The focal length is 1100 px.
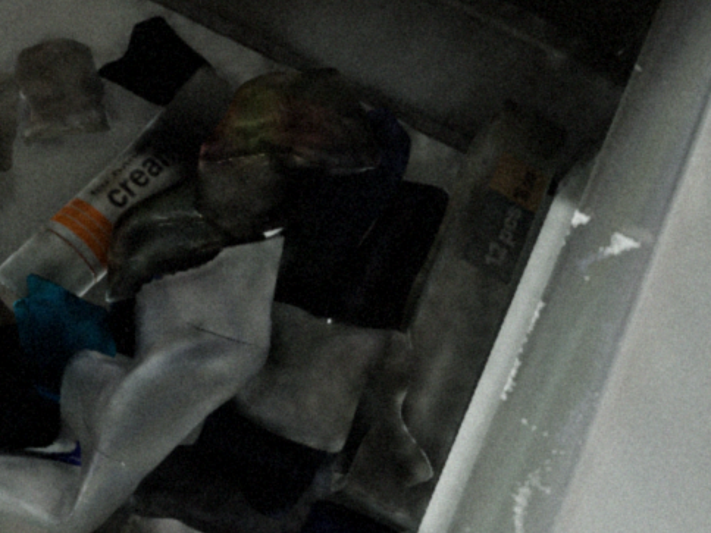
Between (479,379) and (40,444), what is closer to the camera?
(40,444)

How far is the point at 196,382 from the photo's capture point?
0.363m

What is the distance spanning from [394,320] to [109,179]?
125 mm

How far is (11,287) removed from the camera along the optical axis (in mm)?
402

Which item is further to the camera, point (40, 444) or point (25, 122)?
point (25, 122)

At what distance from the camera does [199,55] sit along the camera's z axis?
474mm

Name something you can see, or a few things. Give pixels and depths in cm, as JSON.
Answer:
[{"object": "grey square", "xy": [312, 389], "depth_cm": 36.3}, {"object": "translucent sachet", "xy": [47, 74], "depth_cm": 45.6}]

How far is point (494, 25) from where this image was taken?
429mm

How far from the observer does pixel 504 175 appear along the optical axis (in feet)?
1.440

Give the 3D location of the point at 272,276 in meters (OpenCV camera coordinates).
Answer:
(-0.030, 0.004, 0.393)

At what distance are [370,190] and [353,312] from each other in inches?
1.88

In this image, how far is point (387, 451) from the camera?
39.7 cm

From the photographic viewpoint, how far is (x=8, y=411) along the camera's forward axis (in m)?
0.401

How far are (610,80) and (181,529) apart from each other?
9.23 inches

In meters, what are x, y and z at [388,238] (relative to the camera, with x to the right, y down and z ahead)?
(0.013, -0.011, 0.436)

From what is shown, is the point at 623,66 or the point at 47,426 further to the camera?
the point at 623,66

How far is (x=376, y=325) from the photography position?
16.74 inches

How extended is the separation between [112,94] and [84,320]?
0.124 m
